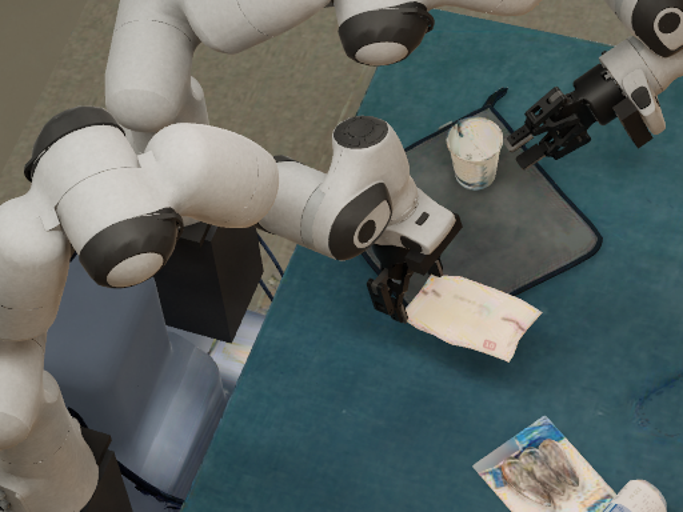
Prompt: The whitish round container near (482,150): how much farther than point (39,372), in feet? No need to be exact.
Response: 2 feet, approximately.

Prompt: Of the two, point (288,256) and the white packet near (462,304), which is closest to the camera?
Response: Pretty sure it's the white packet near (462,304).

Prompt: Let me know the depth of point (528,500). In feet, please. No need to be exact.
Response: That's 10 feet.

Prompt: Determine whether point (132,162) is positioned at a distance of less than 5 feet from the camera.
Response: no

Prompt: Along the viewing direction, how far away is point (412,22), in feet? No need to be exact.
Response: Its depth is about 9 feet.

